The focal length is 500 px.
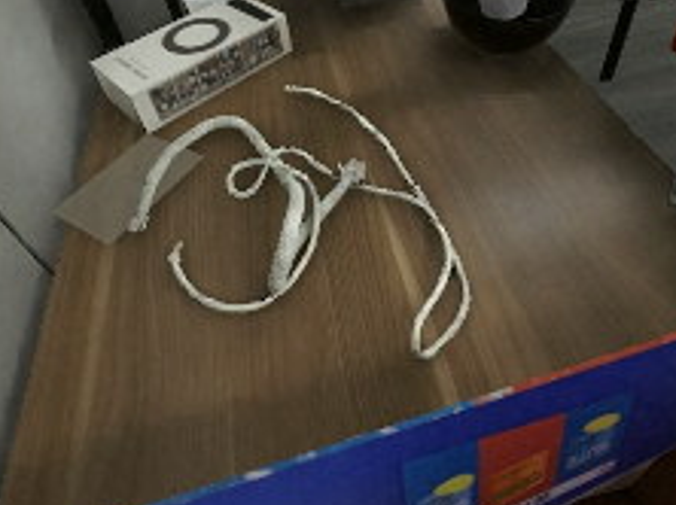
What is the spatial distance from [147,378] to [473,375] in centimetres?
25.3

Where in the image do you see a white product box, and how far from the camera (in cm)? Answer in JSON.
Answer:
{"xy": [211, 59], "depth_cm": 59.1}

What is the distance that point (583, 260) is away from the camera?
1.463 feet

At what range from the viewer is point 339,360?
0.43 m

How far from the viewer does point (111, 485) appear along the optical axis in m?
0.40

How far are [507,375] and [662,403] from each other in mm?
217

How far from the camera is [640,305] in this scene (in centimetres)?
41.9

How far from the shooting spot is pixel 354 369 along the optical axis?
42.1cm

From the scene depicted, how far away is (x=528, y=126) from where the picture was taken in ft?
1.77

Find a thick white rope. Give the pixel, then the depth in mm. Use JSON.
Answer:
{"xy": [156, 168], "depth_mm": 547}

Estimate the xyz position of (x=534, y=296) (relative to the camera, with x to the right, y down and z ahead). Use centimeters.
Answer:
(16.6, 2.6, 43.4)

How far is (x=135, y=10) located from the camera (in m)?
0.65

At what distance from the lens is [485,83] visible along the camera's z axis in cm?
58.8

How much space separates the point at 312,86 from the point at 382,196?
20.9cm

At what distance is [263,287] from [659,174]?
0.40 meters

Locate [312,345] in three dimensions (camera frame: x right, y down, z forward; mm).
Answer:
(-18, 62, 436)

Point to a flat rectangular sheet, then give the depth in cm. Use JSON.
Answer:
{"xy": [95, 202], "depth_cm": 54.7}
